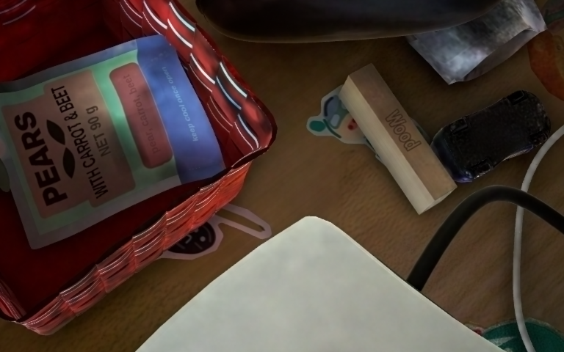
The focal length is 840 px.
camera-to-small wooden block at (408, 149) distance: 16.2 inches
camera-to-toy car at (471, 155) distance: 16.4 inches
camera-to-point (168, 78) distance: 14.3 inches
